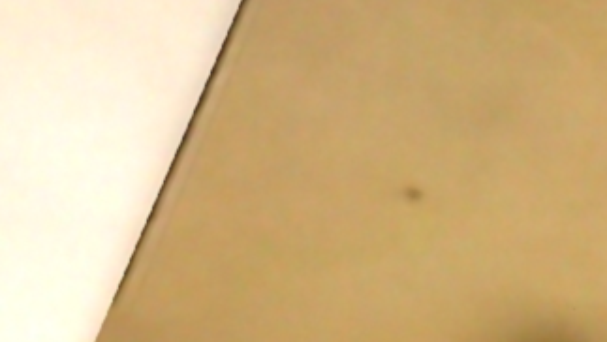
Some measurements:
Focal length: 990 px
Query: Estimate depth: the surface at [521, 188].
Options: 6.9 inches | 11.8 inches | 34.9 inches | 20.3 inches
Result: 11.8 inches
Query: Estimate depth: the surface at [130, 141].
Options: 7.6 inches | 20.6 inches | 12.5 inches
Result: 12.5 inches
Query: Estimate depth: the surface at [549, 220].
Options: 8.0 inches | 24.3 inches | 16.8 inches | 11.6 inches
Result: 11.6 inches
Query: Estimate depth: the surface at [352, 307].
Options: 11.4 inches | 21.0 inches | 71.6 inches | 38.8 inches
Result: 11.4 inches
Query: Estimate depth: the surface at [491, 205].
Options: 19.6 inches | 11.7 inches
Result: 11.7 inches
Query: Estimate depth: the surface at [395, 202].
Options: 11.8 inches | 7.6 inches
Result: 11.8 inches
